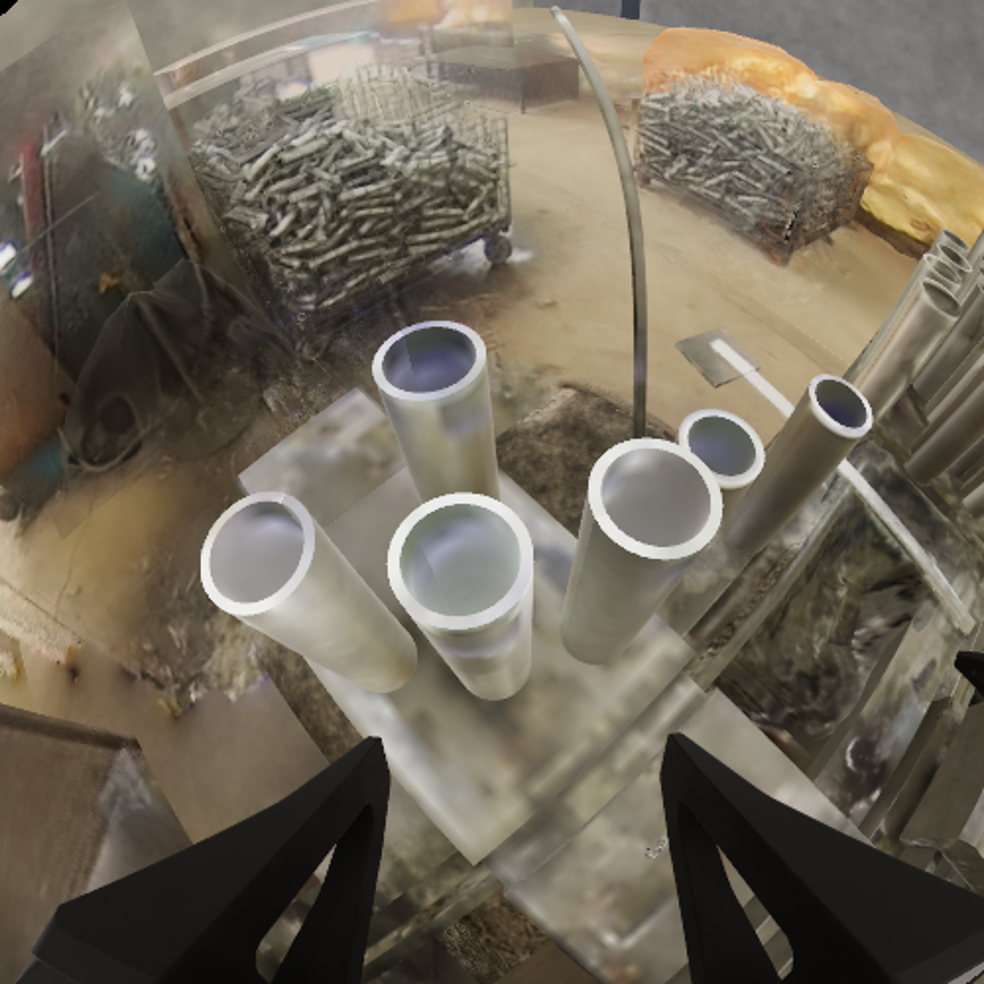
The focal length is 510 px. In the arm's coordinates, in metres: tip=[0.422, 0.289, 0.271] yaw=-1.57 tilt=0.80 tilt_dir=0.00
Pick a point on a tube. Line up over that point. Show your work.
Tube: pixel (475, 550)
Spot straight below the gripper: (526, 761)
Error right in the image: about -0.018 m
Error up in the image: about 0.078 m
Image right, in the arm's axes = (cos(yaw), sin(yaw)) = (cos(-1.57), sin(-1.57)) = (0.001, -1.000)
Image up, in the arm's axes = (-sin(yaw), cos(yaw)) = (1.000, 0.001)
Move = error right * image right + error up * image up = -0.018 * (0.001, -1.000) + 0.078 * (1.000, 0.001) = (0.078, 0.018) m
Target = tip + move = (0.422, 0.289) + (0.078, 0.018) = (0.500, 0.307) m
Distance to move = sqrt(0.078^2 + 0.018^2) = 0.080 m
Lined up already (within 0.02 m)? 0.080 >= 0.02, so no
